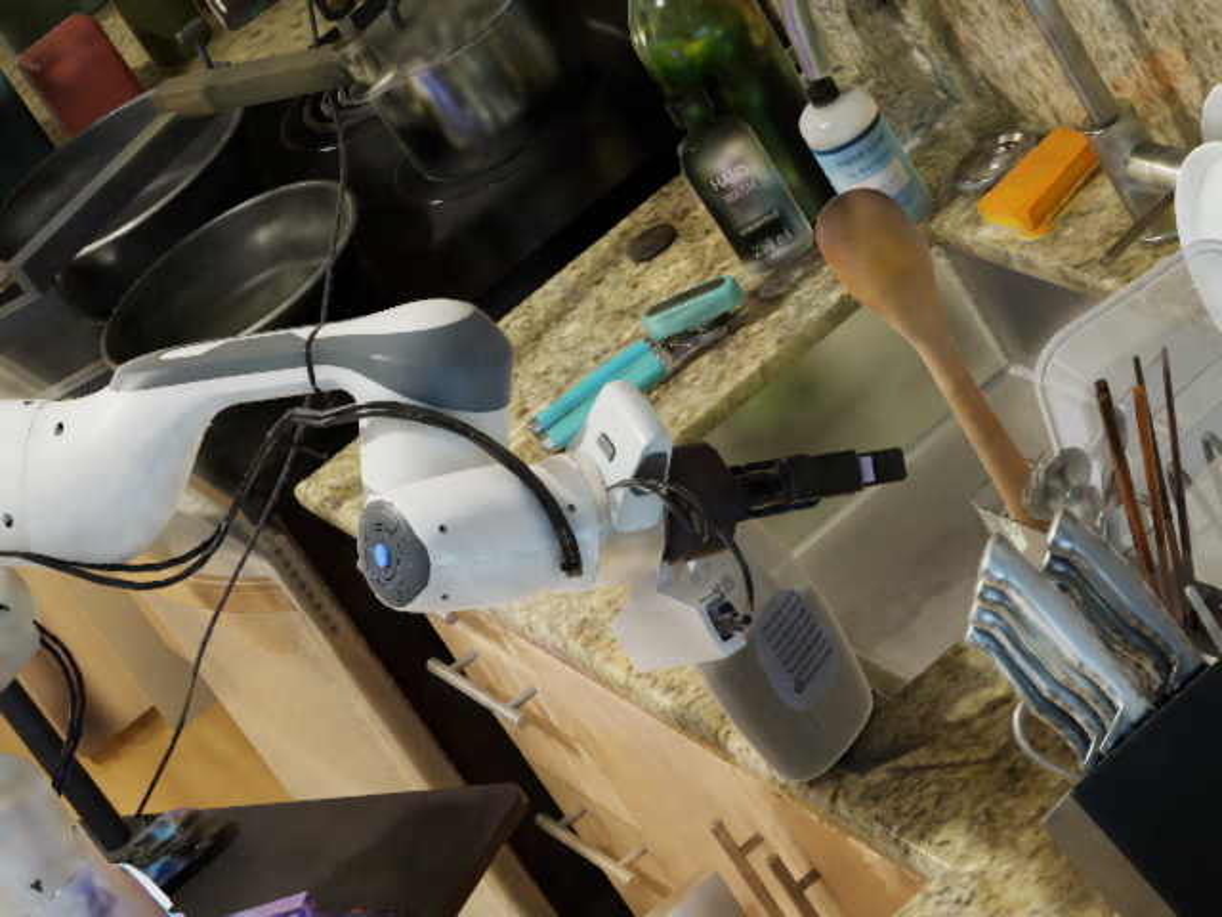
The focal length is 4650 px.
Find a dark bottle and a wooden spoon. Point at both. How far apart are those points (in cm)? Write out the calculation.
Dark bottle: pixel (713, 167), depth ≈ 383.5 cm
Wooden spoon: pixel (865, 245), depth ≈ 307.2 cm
Difference across the image ≈ 13.0 cm
Depth difference = 383.5 − 307.2 = 76.3 cm
Straight-line distance = √(difference across the image² + depth difference²) = √(13.0² + 76.3²) = 77.4 cm
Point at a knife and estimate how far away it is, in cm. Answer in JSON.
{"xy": [1032, 600], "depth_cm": 269.9}
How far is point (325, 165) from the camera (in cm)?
452.8
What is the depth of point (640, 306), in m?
3.960
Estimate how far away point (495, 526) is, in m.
2.868
